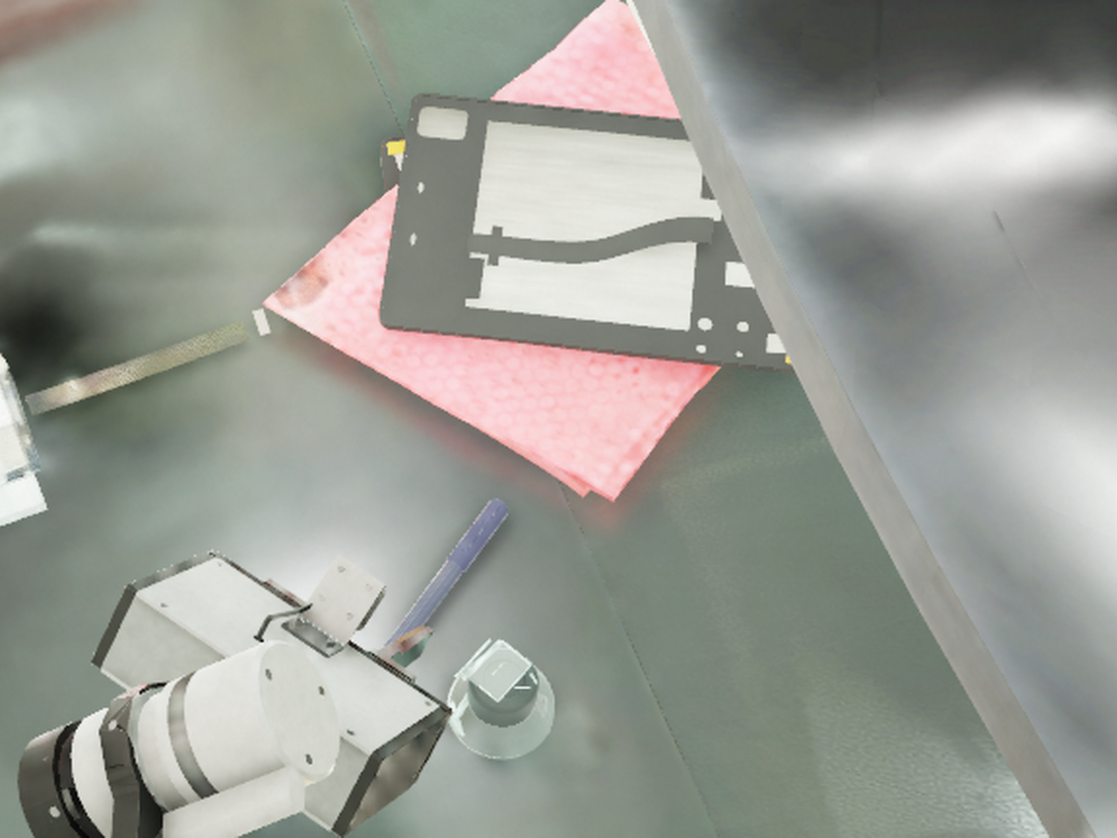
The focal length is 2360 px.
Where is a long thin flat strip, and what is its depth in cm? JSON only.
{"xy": [84, 390], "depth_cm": 132.1}
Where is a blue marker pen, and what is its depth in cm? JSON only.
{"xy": [489, 516], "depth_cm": 126.9}
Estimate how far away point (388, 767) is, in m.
1.035
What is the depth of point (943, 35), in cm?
81.7
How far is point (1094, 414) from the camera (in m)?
0.746
